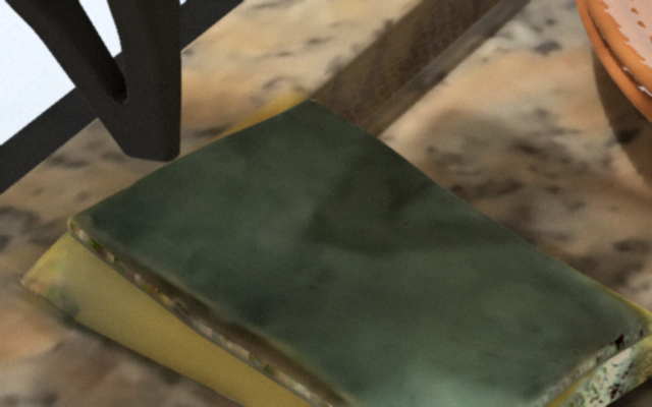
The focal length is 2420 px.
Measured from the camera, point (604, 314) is 54.0 cm away.
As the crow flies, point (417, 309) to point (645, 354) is 5.3 cm.
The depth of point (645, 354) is 54.4 cm.
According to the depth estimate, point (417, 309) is 53.6 cm from the camera.
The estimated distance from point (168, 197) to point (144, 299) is 2.8 cm.
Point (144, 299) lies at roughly 53.9 cm from the camera.
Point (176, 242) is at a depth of 54.6 cm.
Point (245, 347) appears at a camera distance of 52.2 cm.
